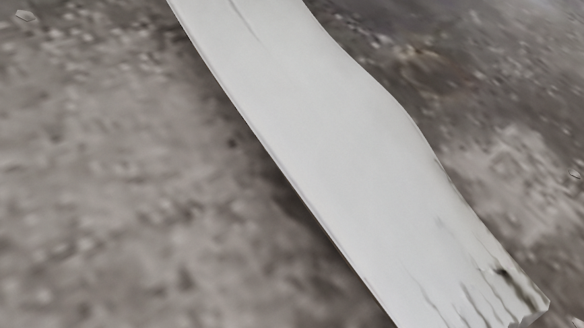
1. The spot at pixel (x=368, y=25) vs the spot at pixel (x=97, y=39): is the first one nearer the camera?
No
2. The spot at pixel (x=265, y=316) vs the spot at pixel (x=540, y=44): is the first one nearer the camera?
Yes
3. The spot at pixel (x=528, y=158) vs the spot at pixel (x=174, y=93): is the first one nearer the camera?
No
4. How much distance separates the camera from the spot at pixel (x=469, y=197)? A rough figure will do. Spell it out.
Twenty-five centimetres
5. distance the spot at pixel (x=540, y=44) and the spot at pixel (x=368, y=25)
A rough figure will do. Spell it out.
Eleven centimetres
